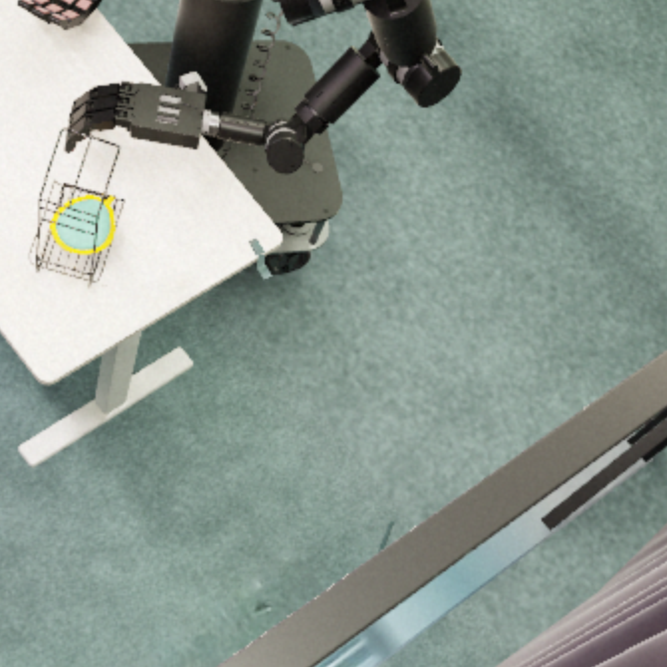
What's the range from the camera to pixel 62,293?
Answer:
2.47 meters.
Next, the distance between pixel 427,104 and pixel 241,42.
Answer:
0.59 meters.
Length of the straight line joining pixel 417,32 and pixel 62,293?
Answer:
0.85 meters.
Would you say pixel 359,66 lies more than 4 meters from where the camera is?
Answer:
No.
